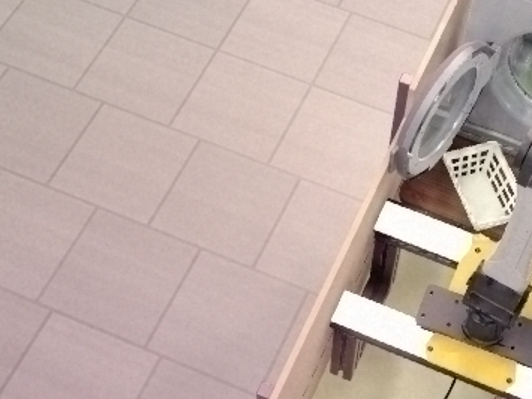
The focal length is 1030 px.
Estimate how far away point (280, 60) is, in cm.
302.8
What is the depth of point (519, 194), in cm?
128.8
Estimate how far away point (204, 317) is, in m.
2.576
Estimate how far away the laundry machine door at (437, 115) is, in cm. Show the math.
True size ≈ 24.0 cm
Edge pixels: (401, 176), (482, 42)
Size in the image = √((482 − 401)² + (176 − 42)²) = 157 px
Depth = focal length × true size ÷ size in the image = 1030 × 24.0 ÷ 157 = 157.5 cm
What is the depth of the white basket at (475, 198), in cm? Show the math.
True size ≈ 14.5 cm
Edge pixels: (469, 147), (503, 223)
Size in the image = √((503 − 469)² + (223 − 147)²) = 83 px
Depth = focal length × true size ÷ size in the image = 1030 × 14.5 ÷ 83 = 179.9 cm
